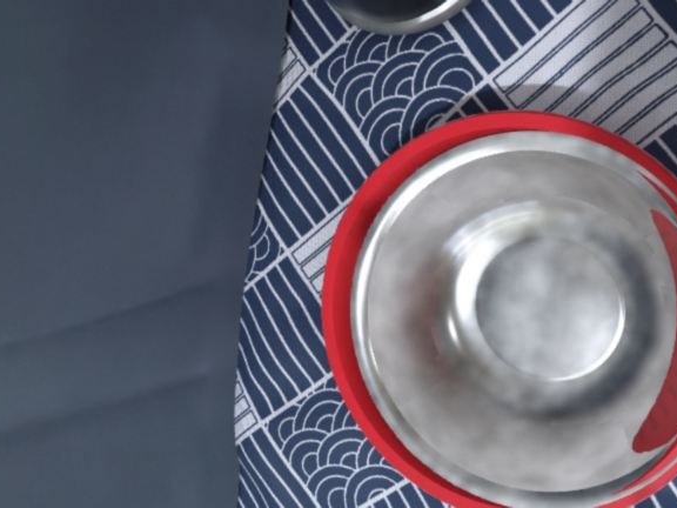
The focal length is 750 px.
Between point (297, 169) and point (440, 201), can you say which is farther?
point (297, 169)

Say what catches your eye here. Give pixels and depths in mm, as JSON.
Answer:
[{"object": "silver steel bowl", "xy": [518, 242], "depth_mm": 386}]

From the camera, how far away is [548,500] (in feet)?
1.099

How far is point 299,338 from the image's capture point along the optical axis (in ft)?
1.478

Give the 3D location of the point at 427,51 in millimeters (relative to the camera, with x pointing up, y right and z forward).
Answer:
(110, 48, 406)

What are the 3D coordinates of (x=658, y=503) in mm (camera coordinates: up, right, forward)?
(-119, 152, 362)

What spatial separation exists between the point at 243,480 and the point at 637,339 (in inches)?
10.33

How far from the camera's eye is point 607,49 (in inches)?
14.33

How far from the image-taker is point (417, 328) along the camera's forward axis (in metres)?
0.396

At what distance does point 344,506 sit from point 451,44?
0.898 ft

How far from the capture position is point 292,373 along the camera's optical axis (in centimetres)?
45.5

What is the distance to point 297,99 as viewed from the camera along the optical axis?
44.5 cm

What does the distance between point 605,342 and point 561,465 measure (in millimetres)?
63

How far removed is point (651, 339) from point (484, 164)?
11.3 centimetres

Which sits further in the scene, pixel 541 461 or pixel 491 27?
pixel 491 27

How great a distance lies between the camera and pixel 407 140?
416 millimetres

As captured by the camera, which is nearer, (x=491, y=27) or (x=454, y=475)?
(x=454, y=475)

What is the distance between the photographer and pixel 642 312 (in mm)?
358
